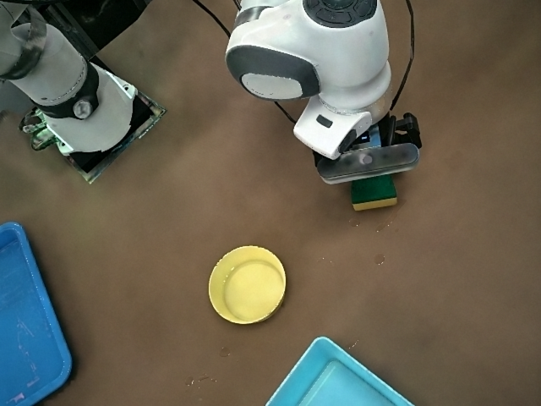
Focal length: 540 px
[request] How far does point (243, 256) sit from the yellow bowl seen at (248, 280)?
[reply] Approximately 1.5 in.
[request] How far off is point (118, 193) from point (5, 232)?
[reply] Approximately 8.5 in.
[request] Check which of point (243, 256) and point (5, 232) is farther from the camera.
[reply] Point (5, 232).
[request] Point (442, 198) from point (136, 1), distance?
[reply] Approximately 30.5 in.
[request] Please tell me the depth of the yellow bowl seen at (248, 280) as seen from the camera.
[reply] Approximately 33.6 in.
